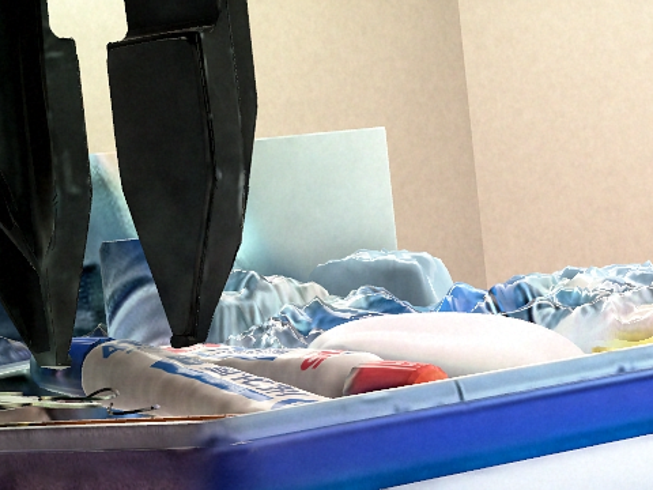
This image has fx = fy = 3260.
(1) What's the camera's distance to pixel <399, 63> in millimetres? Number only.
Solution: 1034
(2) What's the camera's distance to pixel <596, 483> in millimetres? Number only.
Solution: 464
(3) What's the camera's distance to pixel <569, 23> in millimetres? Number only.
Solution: 1022
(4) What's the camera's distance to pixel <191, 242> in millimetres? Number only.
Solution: 541
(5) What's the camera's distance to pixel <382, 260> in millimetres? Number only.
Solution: 635
